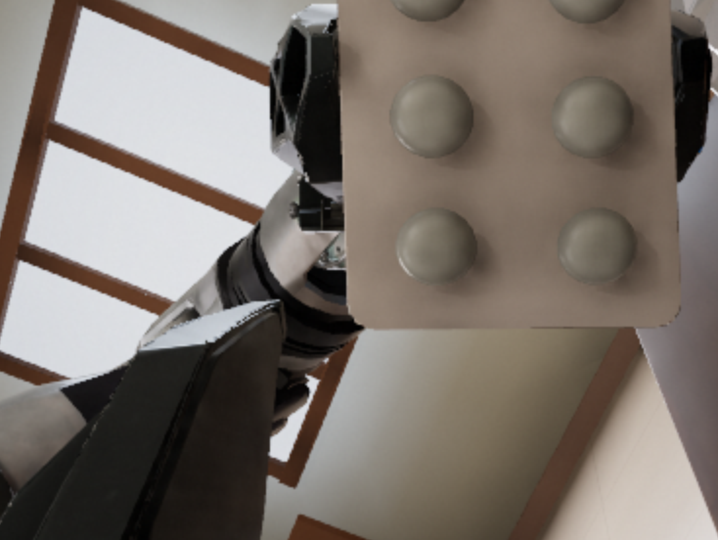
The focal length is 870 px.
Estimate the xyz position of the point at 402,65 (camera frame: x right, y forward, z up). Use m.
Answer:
(0.006, 0.121, 0.028)

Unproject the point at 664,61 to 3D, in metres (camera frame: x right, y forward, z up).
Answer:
(0.042, 0.118, 0.029)

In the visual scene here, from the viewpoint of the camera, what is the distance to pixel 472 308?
12.5 centimetres

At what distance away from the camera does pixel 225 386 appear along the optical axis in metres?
0.084

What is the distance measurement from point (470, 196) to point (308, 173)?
0.032 metres

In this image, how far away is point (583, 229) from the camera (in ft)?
0.389

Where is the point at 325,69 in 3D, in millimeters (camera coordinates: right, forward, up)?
(-4, 119, 27)

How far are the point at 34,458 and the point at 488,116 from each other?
287 millimetres

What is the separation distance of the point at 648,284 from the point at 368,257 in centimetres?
4.1

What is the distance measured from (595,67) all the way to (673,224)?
25mm

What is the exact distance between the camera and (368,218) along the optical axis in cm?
12.4

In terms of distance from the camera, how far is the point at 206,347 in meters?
0.081

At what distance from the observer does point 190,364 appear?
0.258ft

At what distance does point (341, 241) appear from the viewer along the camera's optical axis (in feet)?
1.029

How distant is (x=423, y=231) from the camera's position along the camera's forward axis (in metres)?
0.120

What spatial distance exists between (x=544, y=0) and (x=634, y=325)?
0.047 metres

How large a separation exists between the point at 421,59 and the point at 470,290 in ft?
0.108

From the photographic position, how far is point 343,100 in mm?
122
